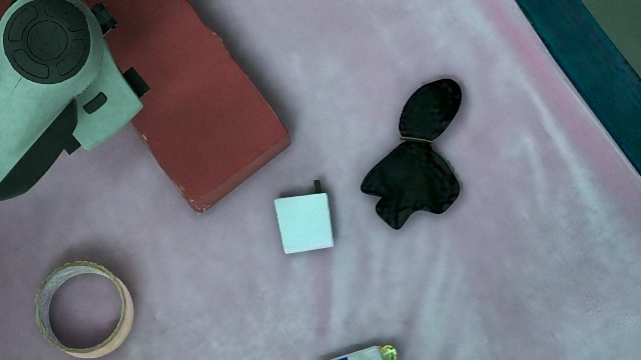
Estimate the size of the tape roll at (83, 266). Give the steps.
Physical span ~ 9.7 cm
Opposite edges: (48, 275), (119, 345)
Span in the image = sqrt((119 - 48)**2 + (345 - 275)**2) = 100 px
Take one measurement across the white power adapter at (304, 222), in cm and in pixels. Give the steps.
Physical span ~ 5.3 cm
Opposite edges: (300, 196), (309, 249)
Span in the image = sqrt((309 - 300)**2 + (249 - 196)**2) = 54 px
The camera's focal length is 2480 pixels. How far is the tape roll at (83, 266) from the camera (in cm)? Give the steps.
Depth = focal length * physical span / span in the image = 2480 * 9.7 / 100 = 240.6 cm
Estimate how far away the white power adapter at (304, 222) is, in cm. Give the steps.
Depth = focal length * physical span / span in the image = 2480 * 5.3 / 54 = 243.4 cm
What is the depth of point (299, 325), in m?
2.404
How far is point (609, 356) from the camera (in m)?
2.387
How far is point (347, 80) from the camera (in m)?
2.438
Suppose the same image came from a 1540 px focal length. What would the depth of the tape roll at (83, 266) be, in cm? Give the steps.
Depth = focal length * physical span / span in the image = 1540 * 9.7 / 100 = 149.4 cm
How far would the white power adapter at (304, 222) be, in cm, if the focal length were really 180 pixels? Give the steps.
Depth = focal length * physical span / span in the image = 180 * 5.3 / 54 = 17.7 cm
